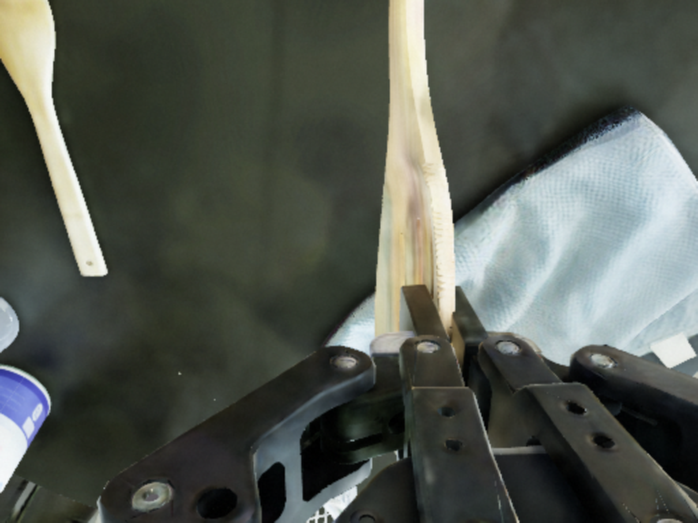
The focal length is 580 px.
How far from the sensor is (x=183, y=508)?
0.266 ft

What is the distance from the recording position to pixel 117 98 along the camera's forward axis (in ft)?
1.661

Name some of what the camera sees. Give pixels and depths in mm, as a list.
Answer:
- wooden fork spoon [19, 55]: 480 mm
- wooden utensil [417, 247]: 180 mm

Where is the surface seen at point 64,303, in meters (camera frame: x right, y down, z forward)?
(-0.316, 0.046, 0.640)

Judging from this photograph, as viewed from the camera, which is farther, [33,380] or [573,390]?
[33,380]

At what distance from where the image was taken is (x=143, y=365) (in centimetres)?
68.9

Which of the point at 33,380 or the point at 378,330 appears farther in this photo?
the point at 33,380

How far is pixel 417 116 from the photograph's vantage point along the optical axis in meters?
0.165

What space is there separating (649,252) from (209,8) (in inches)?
17.90

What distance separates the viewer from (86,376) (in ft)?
2.308

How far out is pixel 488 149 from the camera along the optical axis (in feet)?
1.696

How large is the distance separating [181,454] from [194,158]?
476 millimetres

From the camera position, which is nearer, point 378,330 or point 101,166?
point 378,330

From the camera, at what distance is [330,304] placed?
62.4 cm

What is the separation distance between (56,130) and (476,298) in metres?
0.429

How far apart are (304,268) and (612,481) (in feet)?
1.726

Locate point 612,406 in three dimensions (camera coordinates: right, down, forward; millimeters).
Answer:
(54, 30, 118)

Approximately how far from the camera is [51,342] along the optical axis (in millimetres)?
674
